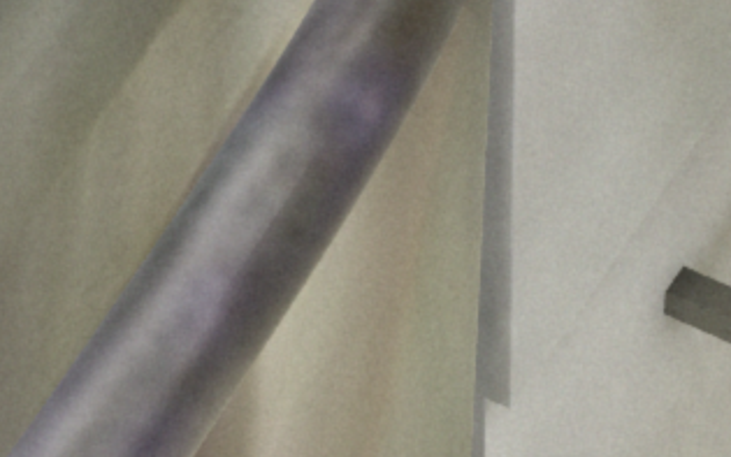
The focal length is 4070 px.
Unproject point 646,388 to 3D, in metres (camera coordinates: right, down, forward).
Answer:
(0.086, 0.049, 1.249)

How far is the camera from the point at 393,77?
0.74 metres

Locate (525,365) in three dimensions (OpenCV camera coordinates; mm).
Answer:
(43, 37, 1097)

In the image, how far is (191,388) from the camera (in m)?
0.69

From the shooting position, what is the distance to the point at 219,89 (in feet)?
2.69

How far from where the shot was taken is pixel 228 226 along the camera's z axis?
27.74 inches

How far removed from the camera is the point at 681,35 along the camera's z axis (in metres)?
1.10

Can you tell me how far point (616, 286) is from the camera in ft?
3.85

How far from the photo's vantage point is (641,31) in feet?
3.52

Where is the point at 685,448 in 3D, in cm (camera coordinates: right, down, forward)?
(10.4, 7.2, 132.3)

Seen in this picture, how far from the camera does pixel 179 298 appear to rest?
0.69m

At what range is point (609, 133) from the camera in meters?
1.08
